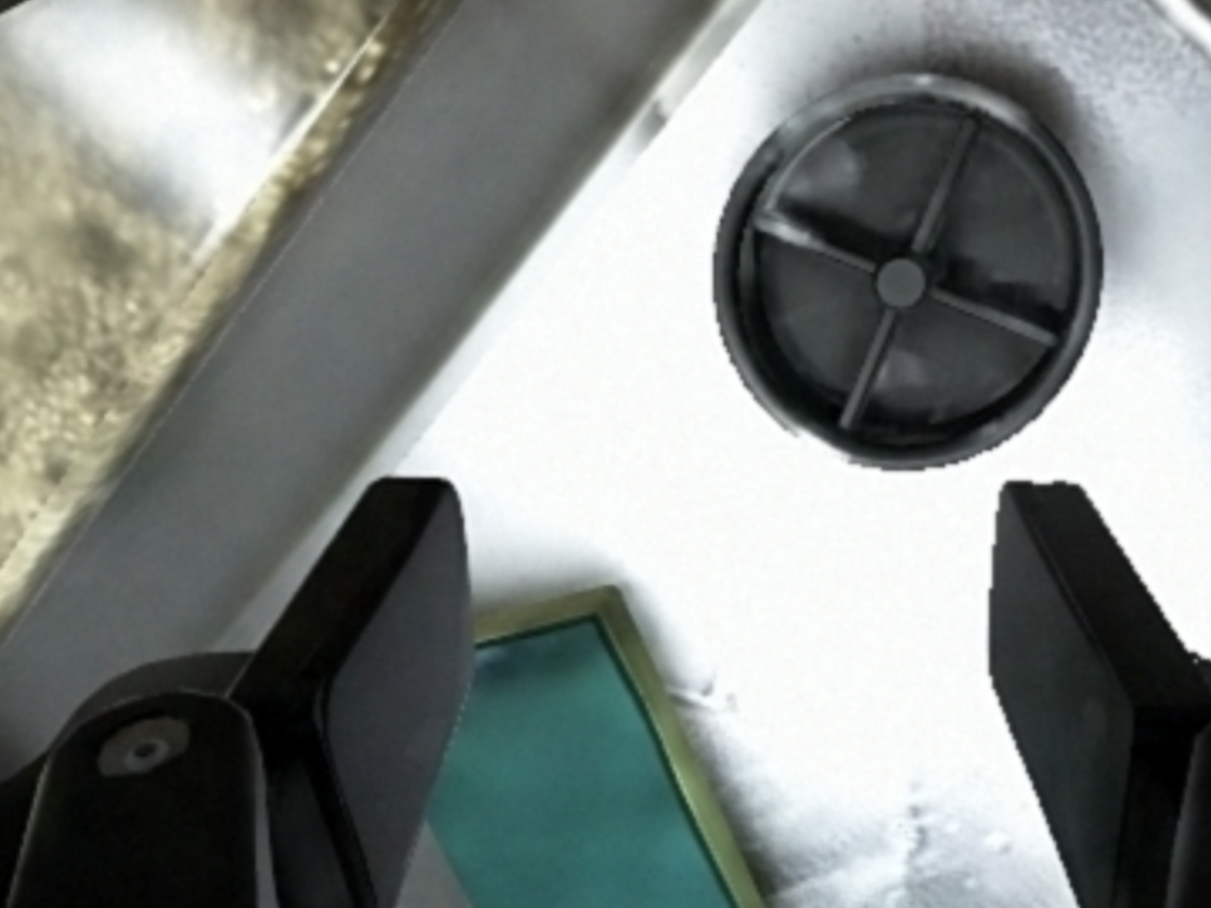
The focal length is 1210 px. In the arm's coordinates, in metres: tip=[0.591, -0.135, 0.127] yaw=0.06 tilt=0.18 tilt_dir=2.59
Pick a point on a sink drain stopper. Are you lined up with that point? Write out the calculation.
Sink drain stopper: at (889, 237)
Spot straight below the gripper: (846, 261)
Gap right in the picture: about 0.009 m
Gap up in the picture: about 0.003 m
Picture right, in the arm's axes = (cos(yaw), sin(yaw)) = (cos(0.06), sin(0.06)) = (0.998, 0.060)
Picture up, in the arm's axes = (-sin(yaw), cos(yaw)) = (-0.060, 0.998)
Move = gap right * picture right + gap up * picture up = 0.009 * (0.998, 0.060) + 0.003 * (-0.060, 0.998) = (0.009, 0.004) m
Goal = tip + move = (0.591, -0.135) + (0.009, 0.004) = (0.600, -0.131) m
Distance to move = sqrt(0.009^2 + 0.004^2) = 0.010 m
Lined up (within 0.02 m)? 0.010 < 0.02, so yes
